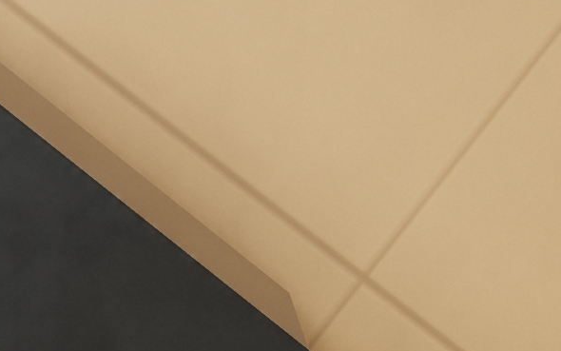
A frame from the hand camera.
1. What depth would a depth sensor at the camera report for point (x=171, y=340)? Reply in plain English.
Around 76.5cm.
2. Tell me the distance from the viewpoint to point (x=46, y=242). Reply in plain English.
75.4cm or so.
3. How far is point (x=123, y=323) from me, looking through this camera? Reply in plain English.
It's about 76.2cm away.
4. From the camera, how far is point (x=50, y=328)? Reply in plain English.
About 75.9cm from the camera.
5. Compute the depth of point (x=25, y=254) in camera coordinates. Reply in plain English.
75.4cm from the camera.
6. If I'm looking through this camera, how far away is point (x=95, y=168)? Reply in plain English.
Close to 80.1cm.
